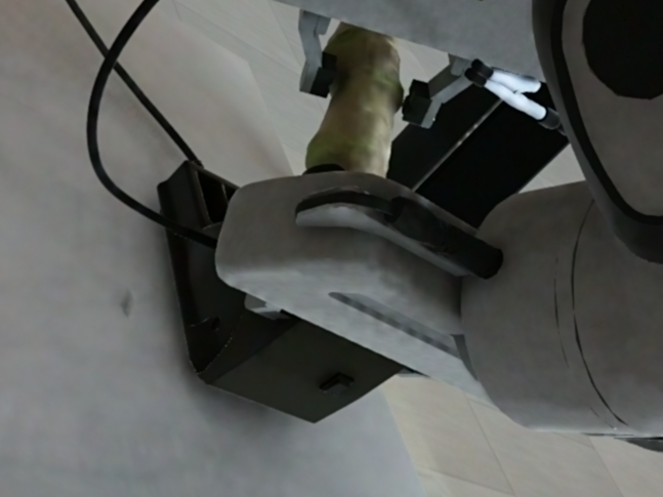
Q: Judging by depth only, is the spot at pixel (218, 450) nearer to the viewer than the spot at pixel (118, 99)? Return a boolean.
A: True
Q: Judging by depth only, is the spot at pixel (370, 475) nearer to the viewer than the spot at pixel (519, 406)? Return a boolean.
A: False
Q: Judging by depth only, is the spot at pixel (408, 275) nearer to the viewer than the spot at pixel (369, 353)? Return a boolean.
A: True
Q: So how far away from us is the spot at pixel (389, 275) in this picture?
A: 12.9 inches.
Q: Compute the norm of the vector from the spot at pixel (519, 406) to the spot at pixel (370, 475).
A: 8.1 inches.
